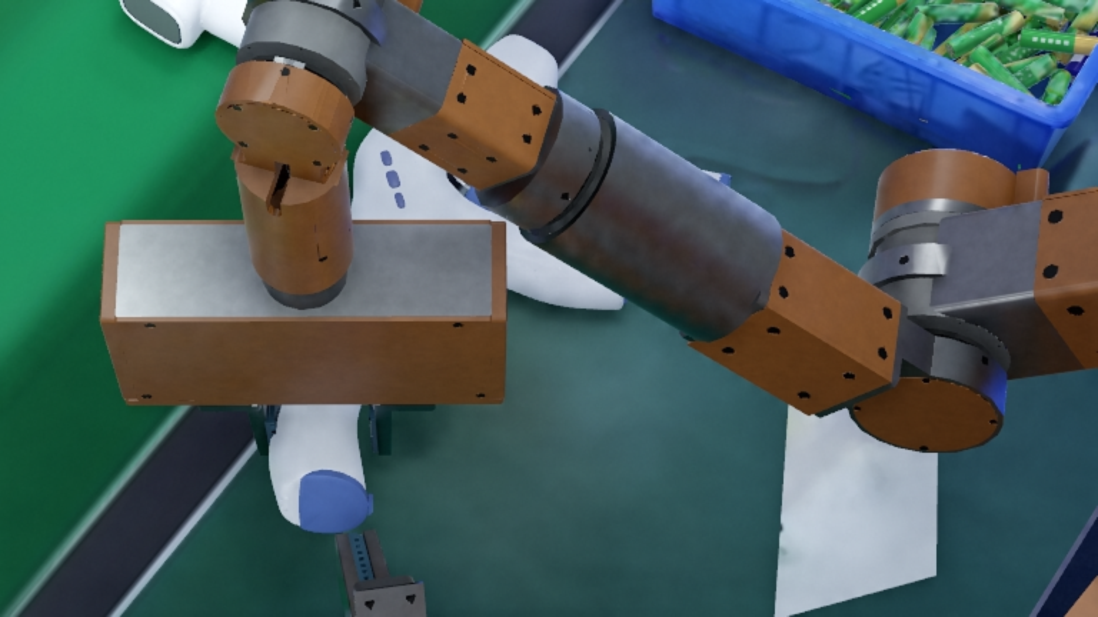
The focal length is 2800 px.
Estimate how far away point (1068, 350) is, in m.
1.124
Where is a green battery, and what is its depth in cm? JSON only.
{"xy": [1028, 40], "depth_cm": 146.1}
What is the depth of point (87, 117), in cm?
146.8
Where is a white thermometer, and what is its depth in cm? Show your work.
Pixel: (318, 477)
Endpoints: (270, 471), (361, 466)
Size in the image = √((361 - 270)² + (471 - 466)²) = 91 px
True size ≈ 3.9 cm
Distance from the camera = focal length × true size / size in the image = 2800 × 3.9 / 91 = 120.0 cm
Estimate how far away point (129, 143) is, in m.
1.460
